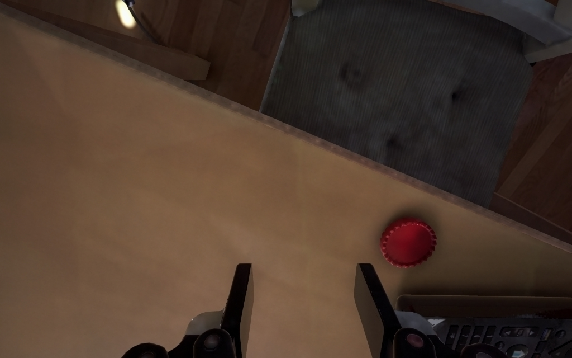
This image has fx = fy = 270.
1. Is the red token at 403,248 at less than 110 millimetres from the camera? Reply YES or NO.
NO
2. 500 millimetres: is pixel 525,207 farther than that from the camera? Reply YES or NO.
YES
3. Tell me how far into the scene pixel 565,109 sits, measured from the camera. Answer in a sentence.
The distance from the camera to pixel 565,109 comes out to 882 millimetres.
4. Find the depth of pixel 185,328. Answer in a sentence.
From the lens, pixel 185,328 is about 190 millimetres away.
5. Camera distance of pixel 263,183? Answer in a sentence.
Pixel 263,183 appears at a camera distance of 155 millimetres.
